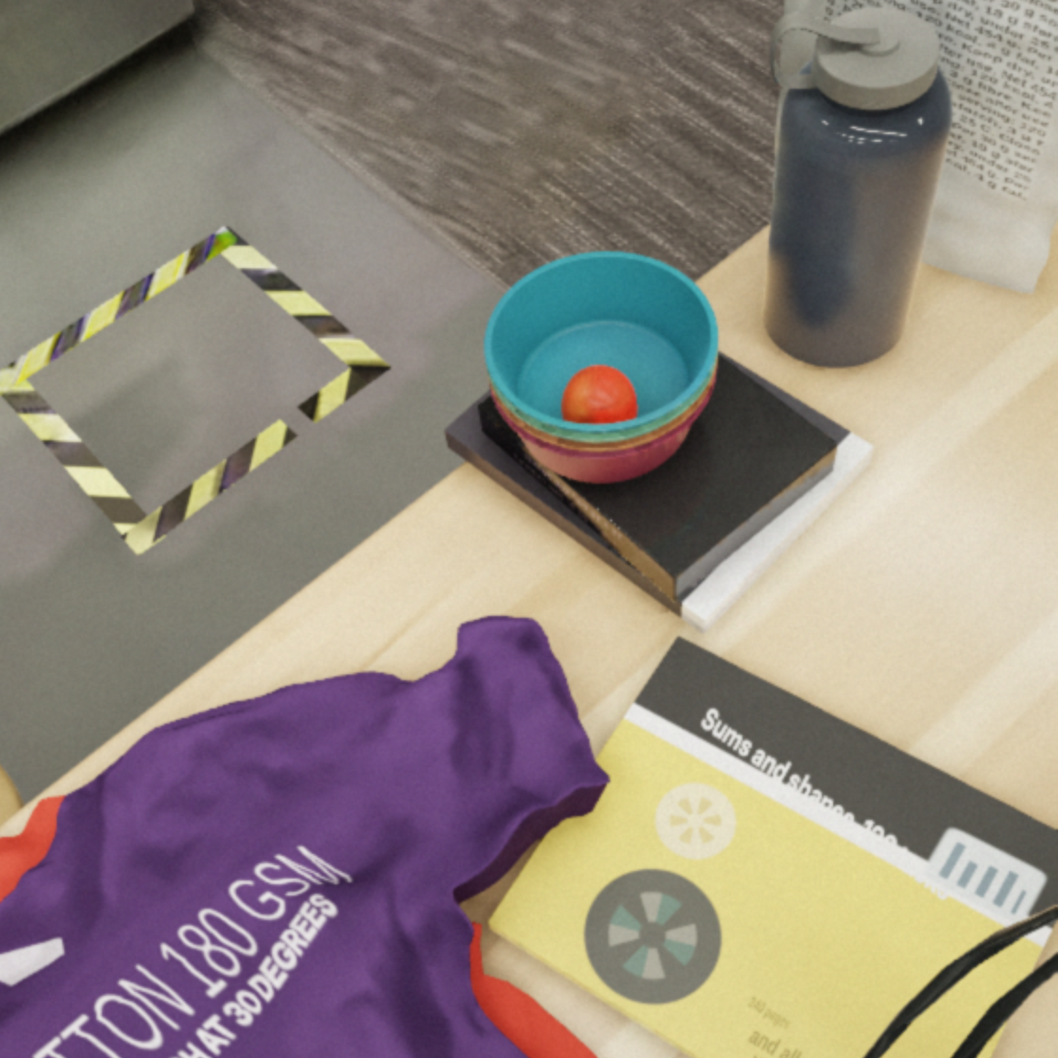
(1) Would the water bottle make it through a 7 in-wide passage?
(1) Yes
(2) No
Solution: 1
(2) What is the distance between the camera and the black box?
(1) 116.0 in
(2) 46.5 in
(3) 73.5 in
(4) 29.5 in
Solution: 4
(3) How distant is the water bottle @ 870,208 from the teal bowl @ 677,348?
(1) 2.6 in
(2) 4.9 in
Solution: 2
(4) How far does the book @ 724,590 lie from the point of view of this shot?
(1) 17.3 in
(2) 51.4 in
(3) 29.9 in
Solution: 3
(5) longest dimension the water bottle
(1) 16.5 in
(2) 11.6 in
(3) 8.2 in
(4) 5.8 in
Solution: 3
